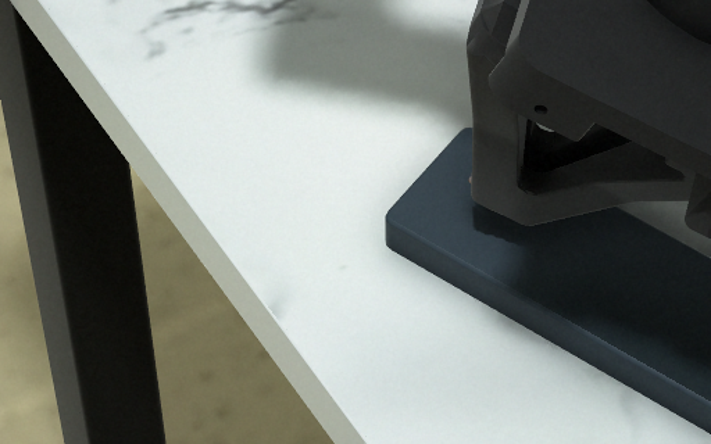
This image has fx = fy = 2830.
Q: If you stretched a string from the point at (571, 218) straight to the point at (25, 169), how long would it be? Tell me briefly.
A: About 32 cm apart.
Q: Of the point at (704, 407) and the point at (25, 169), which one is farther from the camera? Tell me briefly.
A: The point at (25, 169).
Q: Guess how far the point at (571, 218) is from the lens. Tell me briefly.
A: 61 cm, roughly.
